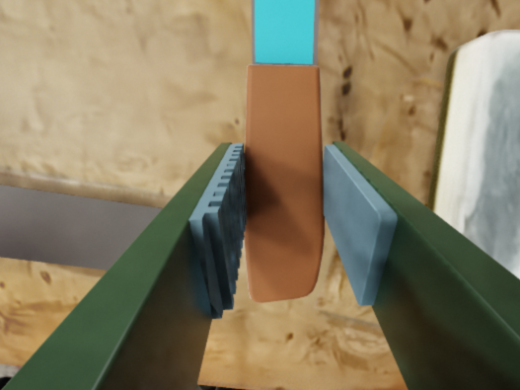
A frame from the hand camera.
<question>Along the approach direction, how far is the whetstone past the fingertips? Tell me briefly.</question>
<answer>0.056 m ahead.</answer>
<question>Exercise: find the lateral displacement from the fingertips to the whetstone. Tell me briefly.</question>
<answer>0.123 m right.</answer>
